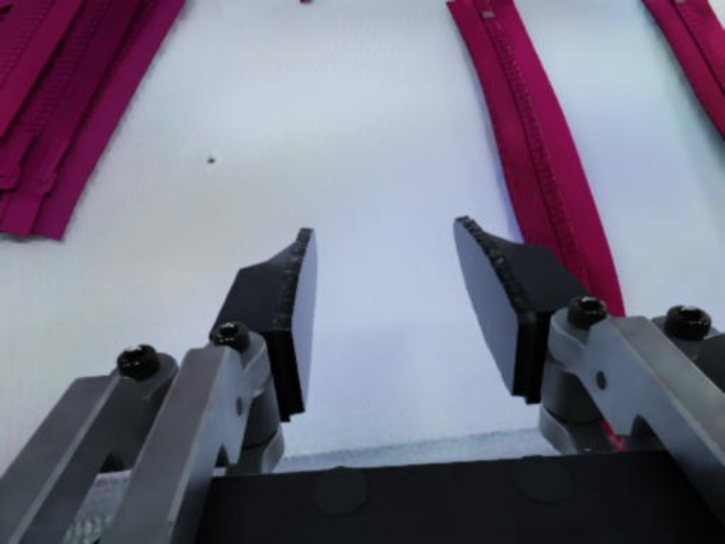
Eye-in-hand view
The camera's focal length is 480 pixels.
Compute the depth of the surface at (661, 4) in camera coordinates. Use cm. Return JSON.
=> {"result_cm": 21}
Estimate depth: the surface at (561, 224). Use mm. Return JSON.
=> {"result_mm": 175}
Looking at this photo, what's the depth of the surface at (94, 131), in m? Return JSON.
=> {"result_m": 0.20}
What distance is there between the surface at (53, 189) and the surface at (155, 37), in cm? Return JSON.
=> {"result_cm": 8}
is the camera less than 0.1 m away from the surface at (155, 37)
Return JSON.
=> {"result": false}
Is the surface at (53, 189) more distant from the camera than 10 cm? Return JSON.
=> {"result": true}
